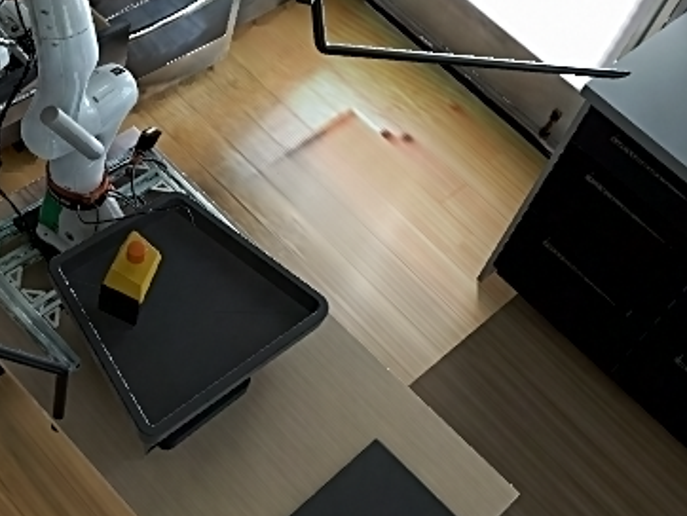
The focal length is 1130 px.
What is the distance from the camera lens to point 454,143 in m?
3.872

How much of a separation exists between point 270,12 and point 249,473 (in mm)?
2254

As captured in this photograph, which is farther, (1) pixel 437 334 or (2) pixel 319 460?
(1) pixel 437 334

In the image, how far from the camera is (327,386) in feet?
7.680

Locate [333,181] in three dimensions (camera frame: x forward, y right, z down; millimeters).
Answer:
(3658, -34, -250)

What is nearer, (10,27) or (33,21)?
(33,21)

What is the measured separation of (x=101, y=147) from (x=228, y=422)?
597 mm

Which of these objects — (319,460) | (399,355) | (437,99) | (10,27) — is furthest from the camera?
(437,99)

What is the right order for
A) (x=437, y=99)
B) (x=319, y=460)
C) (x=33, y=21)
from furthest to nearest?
(x=437, y=99) → (x=319, y=460) → (x=33, y=21)

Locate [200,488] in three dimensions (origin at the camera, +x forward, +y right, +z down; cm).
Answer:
(214.6, -27.1, 43.5)

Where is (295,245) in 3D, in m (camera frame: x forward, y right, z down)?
(3.480, -0.150, -0.038)

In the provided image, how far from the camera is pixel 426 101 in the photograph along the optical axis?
3953 millimetres

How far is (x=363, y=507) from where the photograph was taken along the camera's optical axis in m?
2.194

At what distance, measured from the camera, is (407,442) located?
2.307 m

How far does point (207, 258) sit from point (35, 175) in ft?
4.382

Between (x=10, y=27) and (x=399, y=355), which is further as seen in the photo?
(x=399, y=355)

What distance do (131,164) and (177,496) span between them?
30.80 inches

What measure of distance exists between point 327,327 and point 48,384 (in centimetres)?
59.6

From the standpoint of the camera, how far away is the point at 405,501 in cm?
222.3

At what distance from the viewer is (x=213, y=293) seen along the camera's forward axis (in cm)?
221.7

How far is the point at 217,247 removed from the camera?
2282 millimetres

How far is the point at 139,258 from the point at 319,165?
1.673 metres

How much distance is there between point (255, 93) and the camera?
12.445 feet
